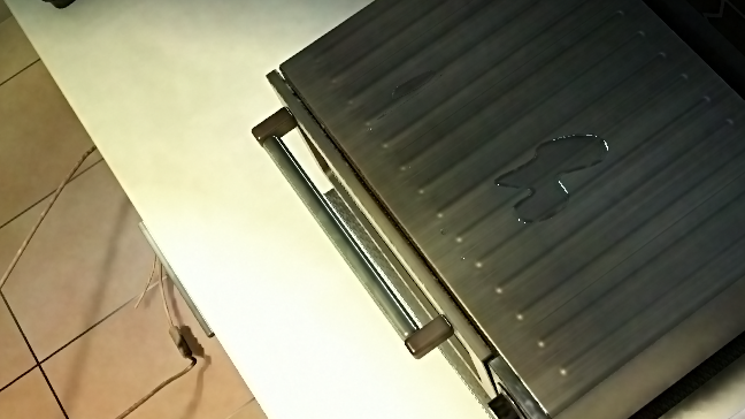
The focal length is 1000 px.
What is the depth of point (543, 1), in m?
0.911
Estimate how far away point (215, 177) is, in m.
1.196
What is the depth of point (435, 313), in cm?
99.6
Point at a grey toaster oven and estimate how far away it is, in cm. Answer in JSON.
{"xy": [488, 63], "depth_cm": 89.7}
